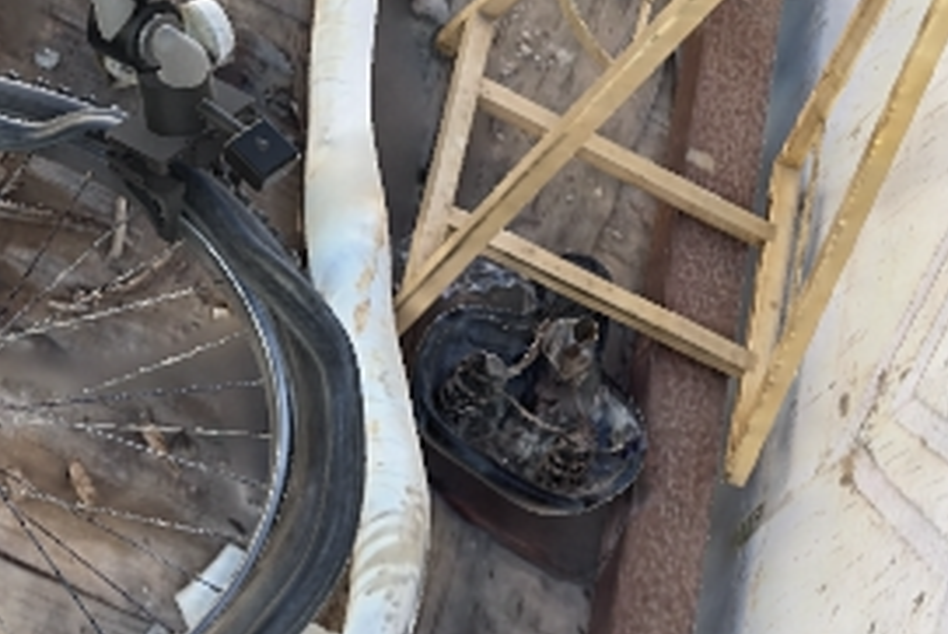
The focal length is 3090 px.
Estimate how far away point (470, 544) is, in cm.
258.7
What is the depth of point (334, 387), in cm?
227.8
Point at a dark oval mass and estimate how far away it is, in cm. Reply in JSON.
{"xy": [491, 383], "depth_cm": 255.7}
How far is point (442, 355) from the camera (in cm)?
261.7
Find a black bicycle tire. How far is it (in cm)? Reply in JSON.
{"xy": [351, 436], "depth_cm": 225.1}
